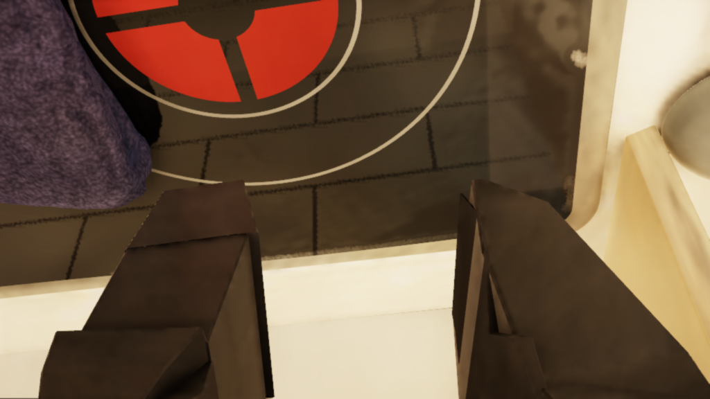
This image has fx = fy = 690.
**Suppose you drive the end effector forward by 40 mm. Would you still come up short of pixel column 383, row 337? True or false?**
True.

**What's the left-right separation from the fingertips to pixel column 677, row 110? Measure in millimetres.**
right 76

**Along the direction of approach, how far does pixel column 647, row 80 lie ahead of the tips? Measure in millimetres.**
80

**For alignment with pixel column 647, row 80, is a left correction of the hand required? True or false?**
False.

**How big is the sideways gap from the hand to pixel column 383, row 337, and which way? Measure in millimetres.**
right 10

